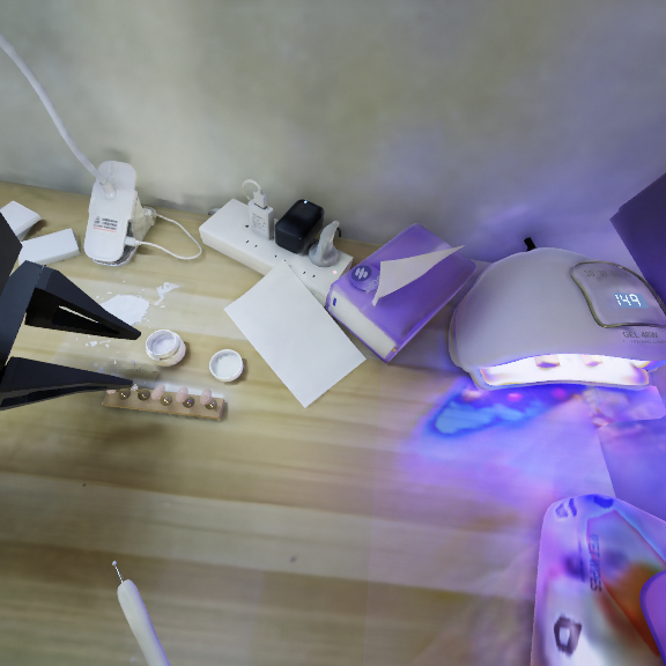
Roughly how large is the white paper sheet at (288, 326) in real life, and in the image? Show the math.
Actual size ≈ 15.0 cm
Edge pixels: (255, 285), (335, 383)
Size in the image = √((335 - 255)² + (383 - 285)²) = 127 px
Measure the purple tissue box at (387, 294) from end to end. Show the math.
Actual size ≈ 16.1 cm
Edge pixels: (350, 331), (443, 240)
Size in the image = √((443 - 350)² + (331 - 240)²) = 130 px
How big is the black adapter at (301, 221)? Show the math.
Actual size ≈ 7.1 cm
Edge pixels: (281, 247), (316, 203)
Size in the image = √((316 - 281)² + (247 - 203)²) = 56 px
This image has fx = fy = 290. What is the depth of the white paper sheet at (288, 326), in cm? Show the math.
Distance from the camera = focal length · actual size / size in the image = 290 · 15.0 / 127 = 34.3 cm
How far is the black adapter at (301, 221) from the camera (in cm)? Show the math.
Distance from the camera = focal length · actual size / size in the image = 290 · 7.1 / 56 = 36.8 cm
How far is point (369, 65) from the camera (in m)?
0.272
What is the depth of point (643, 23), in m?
0.229
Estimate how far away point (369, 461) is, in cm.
28.7
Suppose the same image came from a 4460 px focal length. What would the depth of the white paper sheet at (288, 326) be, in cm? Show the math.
Distance from the camera = focal length · actual size / size in the image = 4460 · 15.0 / 127 = 526.8 cm
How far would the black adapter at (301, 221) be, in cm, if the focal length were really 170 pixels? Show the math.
Distance from the camera = focal length · actual size / size in the image = 170 · 7.1 / 56 = 21.6 cm
